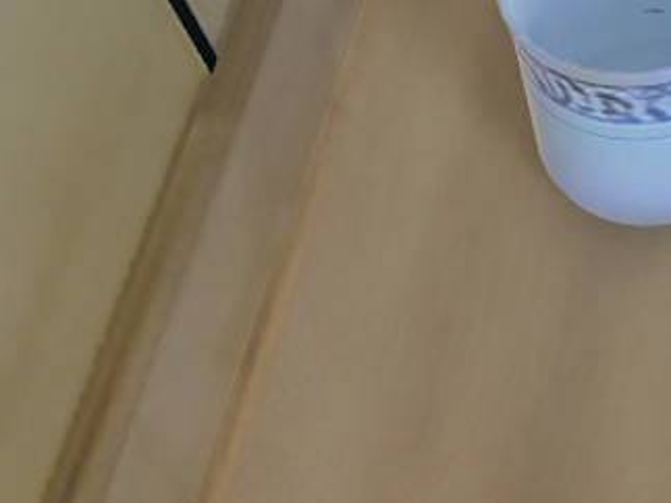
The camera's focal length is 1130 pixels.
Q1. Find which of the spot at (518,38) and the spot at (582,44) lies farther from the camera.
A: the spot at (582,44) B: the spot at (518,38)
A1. A

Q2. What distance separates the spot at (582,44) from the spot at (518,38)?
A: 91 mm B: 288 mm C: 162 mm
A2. A

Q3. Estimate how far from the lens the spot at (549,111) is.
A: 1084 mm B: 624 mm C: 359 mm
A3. C

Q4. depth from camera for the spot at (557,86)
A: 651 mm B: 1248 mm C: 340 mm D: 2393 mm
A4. C

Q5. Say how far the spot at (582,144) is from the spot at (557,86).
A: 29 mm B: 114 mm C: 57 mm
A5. A

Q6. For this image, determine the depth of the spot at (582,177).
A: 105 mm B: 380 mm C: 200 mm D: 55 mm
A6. B

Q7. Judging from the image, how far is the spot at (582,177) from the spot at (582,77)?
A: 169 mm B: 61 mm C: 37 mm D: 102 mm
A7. B

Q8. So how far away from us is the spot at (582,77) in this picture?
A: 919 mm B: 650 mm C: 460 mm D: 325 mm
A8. D

